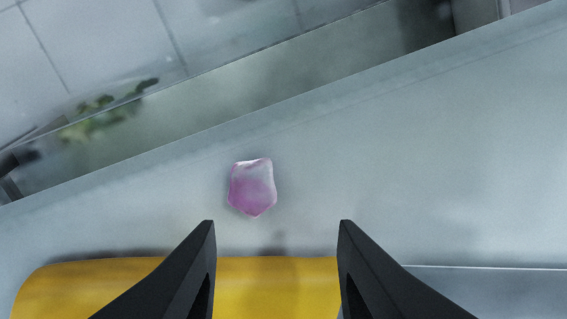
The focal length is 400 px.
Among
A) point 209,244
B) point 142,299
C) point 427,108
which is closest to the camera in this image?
point 142,299

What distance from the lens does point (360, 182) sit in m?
0.16

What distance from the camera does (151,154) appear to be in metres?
0.17

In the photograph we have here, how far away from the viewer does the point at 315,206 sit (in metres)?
0.17

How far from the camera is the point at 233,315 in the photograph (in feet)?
0.53

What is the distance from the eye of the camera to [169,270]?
8.2cm

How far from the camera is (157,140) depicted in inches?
32.08

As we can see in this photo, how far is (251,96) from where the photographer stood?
78.7 cm

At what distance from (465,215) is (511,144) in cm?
3.3

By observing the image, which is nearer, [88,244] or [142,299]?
[142,299]

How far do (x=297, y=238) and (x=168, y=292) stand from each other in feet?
0.33

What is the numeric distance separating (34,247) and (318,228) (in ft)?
0.40

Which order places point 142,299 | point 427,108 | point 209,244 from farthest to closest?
point 427,108 > point 209,244 > point 142,299

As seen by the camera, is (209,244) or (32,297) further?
(32,297)

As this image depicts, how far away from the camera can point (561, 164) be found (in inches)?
6.33

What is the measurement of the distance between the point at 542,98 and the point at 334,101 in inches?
2.93

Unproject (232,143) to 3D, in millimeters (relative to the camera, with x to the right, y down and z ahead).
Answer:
(-20, -6, 153)

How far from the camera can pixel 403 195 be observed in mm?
164

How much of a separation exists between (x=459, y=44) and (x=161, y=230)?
138 mm

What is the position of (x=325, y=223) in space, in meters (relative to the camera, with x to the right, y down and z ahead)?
(0.017, 0.026, 0.168)

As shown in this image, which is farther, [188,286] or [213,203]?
[213,203]

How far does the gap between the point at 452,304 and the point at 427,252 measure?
0.11 meters

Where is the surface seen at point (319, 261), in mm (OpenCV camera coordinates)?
(15, 41, 165)
